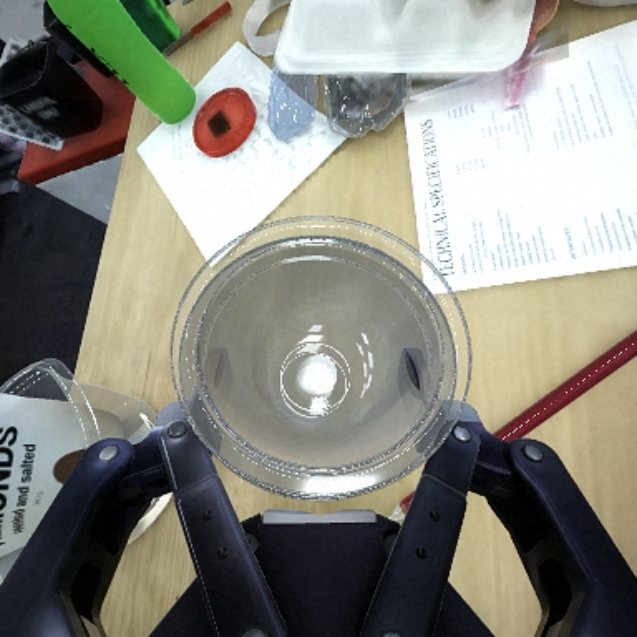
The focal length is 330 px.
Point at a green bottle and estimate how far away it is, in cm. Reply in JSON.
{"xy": [126, 52], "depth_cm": 38.2}
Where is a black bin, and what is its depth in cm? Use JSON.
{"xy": [52, 83], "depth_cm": 79.9}
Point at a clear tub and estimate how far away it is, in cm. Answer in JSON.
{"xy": [302, 340], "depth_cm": 16.1}
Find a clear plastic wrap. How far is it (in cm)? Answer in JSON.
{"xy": [299, 98], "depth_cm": 35.7}
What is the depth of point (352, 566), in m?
0.076
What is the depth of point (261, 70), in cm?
43.7
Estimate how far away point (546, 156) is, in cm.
27.3
